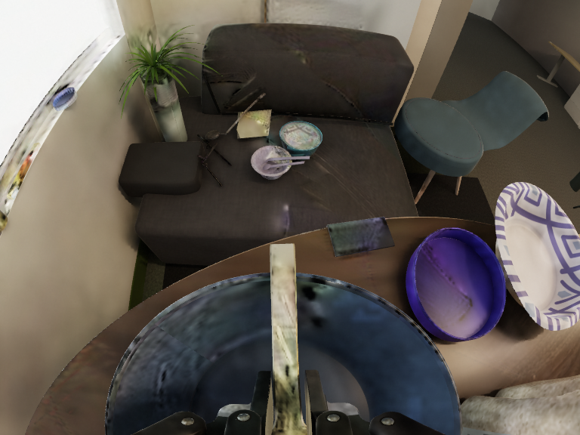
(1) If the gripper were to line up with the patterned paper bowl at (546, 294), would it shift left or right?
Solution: right
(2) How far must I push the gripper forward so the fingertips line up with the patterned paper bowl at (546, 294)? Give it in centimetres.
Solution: 6.6
